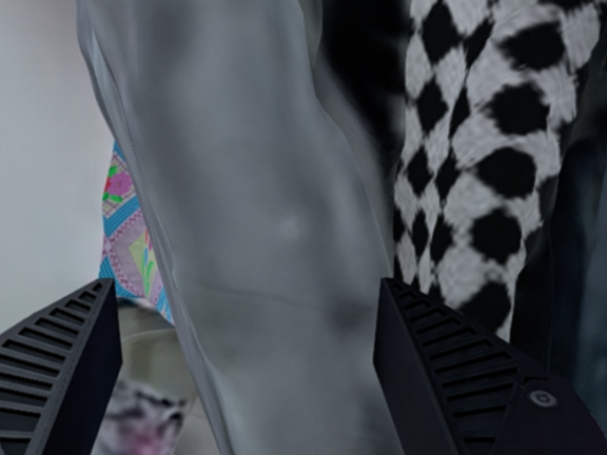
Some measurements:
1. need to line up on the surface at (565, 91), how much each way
91 millimetres to the right, 55 millimetres up
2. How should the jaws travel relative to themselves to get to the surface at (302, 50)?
14 millimetres to the right, 70 millimetres up, 6 millimetres forward
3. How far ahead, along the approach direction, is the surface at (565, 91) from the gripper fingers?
27 millimetres
